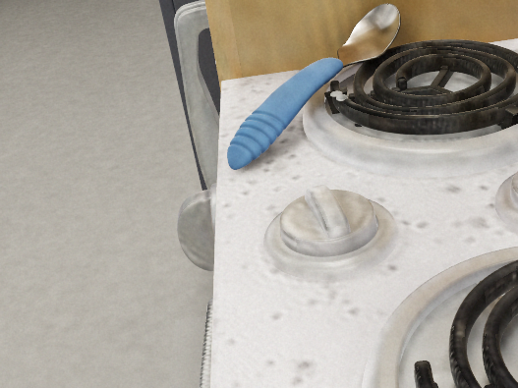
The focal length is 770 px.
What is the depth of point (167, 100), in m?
1.98
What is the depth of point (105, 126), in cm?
189.5
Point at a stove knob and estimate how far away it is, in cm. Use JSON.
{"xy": [344, 224], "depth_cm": 28.8}
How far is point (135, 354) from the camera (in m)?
1.18
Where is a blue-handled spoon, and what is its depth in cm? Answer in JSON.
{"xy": [372, 25], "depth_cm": 42.7}
